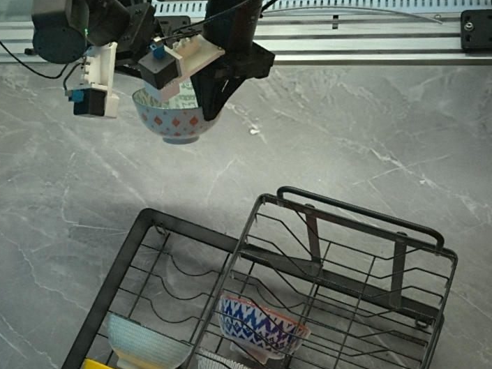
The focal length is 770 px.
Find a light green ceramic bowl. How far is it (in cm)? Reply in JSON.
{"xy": [128, 338], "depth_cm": 92.2}
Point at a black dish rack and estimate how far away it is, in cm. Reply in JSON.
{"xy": [170, 222], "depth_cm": 104.8}
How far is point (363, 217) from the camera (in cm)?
104.9
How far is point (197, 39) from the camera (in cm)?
85.2
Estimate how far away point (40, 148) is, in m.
1.218
